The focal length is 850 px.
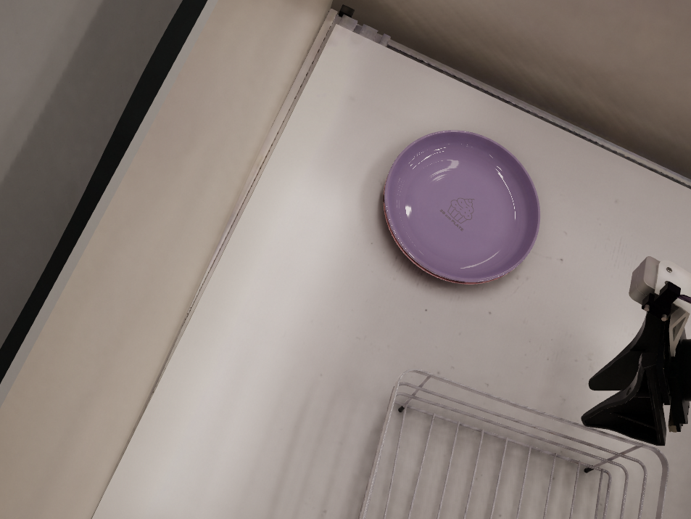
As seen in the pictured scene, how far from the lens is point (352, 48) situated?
1.11 metres

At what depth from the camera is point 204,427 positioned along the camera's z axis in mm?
922

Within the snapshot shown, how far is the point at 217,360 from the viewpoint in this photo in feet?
3.11

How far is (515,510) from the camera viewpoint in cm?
96.1

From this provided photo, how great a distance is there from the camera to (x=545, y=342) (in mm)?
1033

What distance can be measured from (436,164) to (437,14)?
20.9cm

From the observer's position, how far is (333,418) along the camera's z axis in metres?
0.95

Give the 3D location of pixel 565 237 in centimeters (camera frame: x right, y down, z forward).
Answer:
(28.1, -2.8, 108.3)

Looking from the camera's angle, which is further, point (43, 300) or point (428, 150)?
point (43, 300)

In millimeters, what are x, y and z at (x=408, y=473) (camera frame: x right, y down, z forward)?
(71, 240, 950)

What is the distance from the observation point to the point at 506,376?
1009 mm

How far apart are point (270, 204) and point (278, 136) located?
10.4cm

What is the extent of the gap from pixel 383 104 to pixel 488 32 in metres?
0.17

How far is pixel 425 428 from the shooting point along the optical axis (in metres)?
0.97

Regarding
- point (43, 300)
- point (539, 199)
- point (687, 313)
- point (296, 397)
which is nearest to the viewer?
point (687, 313)

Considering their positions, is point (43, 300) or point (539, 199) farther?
point (43, 300)

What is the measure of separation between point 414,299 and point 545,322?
0.551 feet
